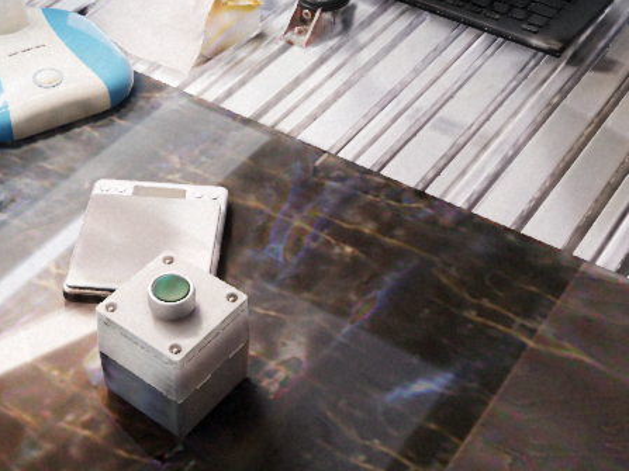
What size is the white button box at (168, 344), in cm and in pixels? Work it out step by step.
Actual span: about 9.9 cm
Edges: (128, 401), (216, 277)
Span in the image = sqrt((216 - 128)^2 + (401 - 277)^2) = 152 px
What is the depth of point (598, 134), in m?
0.86
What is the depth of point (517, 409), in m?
0.65
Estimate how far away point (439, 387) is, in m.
0.67
